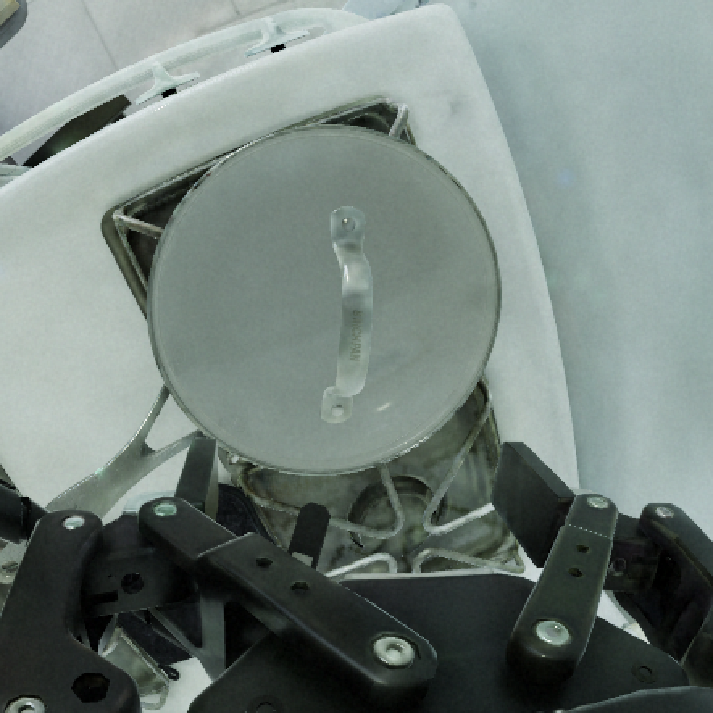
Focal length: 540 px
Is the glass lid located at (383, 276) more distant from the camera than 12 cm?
Yes.

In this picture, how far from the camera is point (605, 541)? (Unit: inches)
3.8

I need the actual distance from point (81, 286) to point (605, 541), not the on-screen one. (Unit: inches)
13.9

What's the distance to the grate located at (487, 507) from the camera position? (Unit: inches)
17.5

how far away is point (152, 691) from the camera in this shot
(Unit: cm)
47.3

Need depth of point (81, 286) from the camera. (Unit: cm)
34.2

